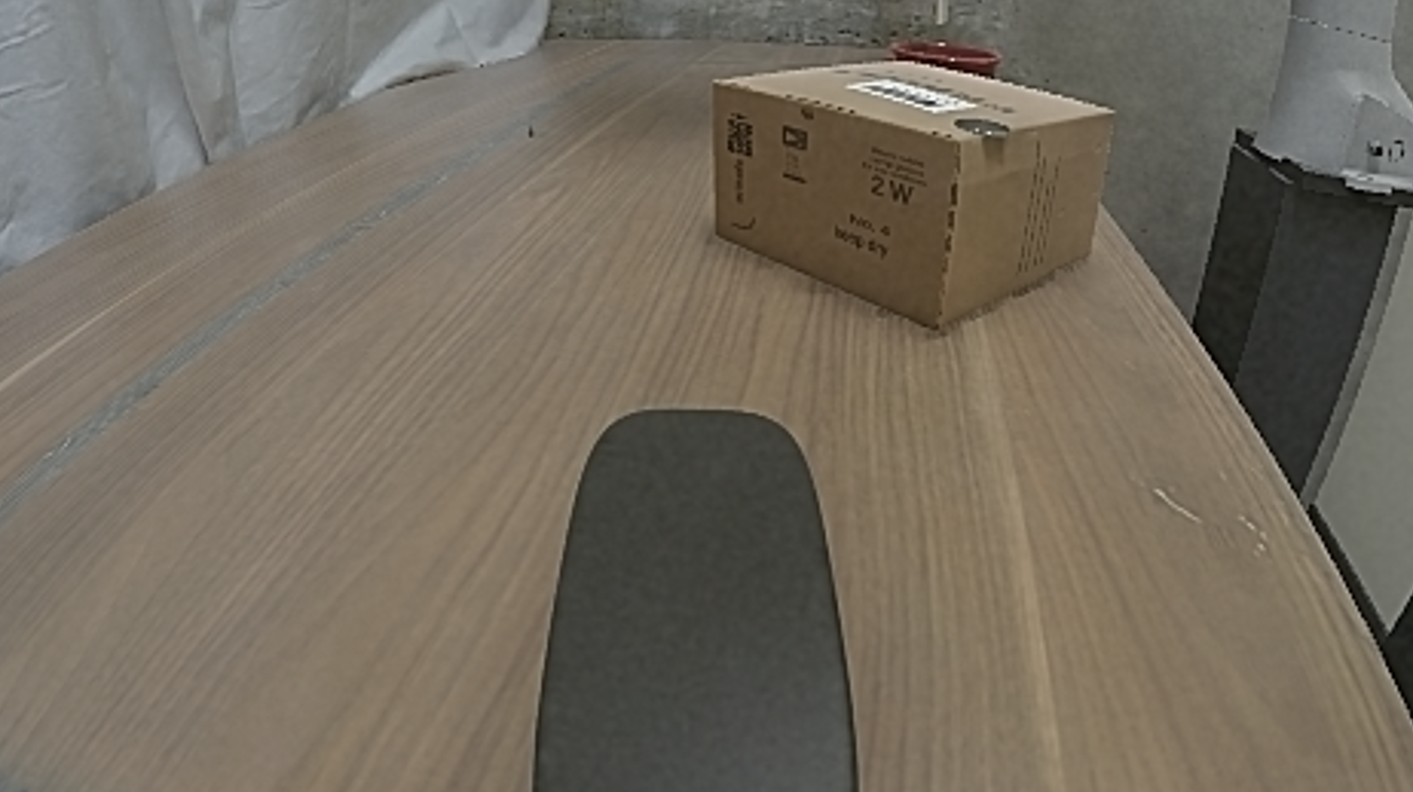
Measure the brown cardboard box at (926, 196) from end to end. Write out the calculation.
Real size ≈ 20.9 cm
Edges: (712, 153), (1094, 230)
Size in pixels = √((1094 − 712)² + (230 − 153)²) = 390 px
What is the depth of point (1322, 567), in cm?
21.9
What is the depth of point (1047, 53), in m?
1.164
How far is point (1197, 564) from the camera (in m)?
0.225
